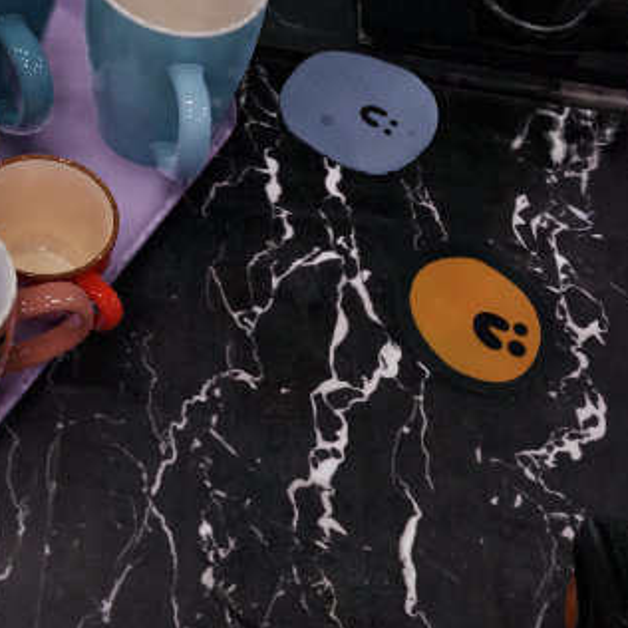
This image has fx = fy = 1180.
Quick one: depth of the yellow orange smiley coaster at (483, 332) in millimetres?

599

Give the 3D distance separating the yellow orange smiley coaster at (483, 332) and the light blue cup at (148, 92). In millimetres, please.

203

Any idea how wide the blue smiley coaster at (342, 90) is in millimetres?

84

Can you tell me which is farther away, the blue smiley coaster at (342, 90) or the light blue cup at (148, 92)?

blue smiley coaster

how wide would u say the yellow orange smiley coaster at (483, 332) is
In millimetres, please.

89

